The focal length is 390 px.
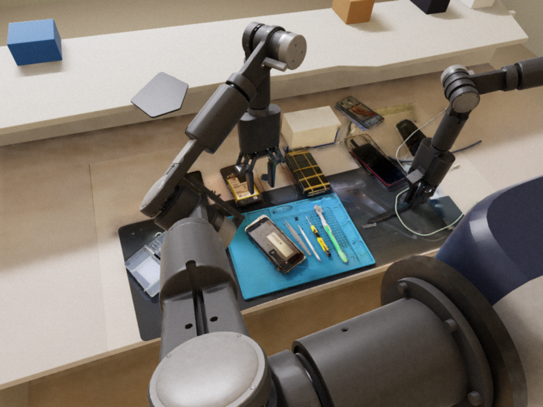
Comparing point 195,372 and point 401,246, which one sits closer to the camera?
point 195,372

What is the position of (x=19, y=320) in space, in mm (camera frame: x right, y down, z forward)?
(-533, 249, 834)

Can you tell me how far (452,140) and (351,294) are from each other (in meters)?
1.024

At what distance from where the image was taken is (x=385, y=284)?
446 millimetres

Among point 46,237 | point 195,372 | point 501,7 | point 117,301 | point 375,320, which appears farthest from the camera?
point 501,7

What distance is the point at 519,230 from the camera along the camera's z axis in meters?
0.350

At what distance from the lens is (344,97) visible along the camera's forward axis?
1.391 metres

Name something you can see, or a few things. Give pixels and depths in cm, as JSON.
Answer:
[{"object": "dark flat rectangle", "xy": [448, 213], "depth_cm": 107.6}, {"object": "red edged phone", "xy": [375, 167], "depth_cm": 116.1}, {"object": "black desk mat", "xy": [383, 238], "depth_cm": 102.2}, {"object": "green white toothbrush", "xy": [329, 231], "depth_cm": 100.4}]

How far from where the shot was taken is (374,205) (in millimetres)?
1089

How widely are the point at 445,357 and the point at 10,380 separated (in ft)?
2.649

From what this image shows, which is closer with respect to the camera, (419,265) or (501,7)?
(419,265)

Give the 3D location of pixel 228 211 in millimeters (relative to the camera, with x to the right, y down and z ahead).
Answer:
(-73, 14, 671)

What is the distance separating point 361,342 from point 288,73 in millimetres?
875

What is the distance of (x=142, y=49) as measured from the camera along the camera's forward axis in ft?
3.624

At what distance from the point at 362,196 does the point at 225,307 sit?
2.618 ft

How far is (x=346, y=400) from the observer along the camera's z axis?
1.009ft

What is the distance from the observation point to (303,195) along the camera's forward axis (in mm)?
1096

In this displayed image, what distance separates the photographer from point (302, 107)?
52.86 inches
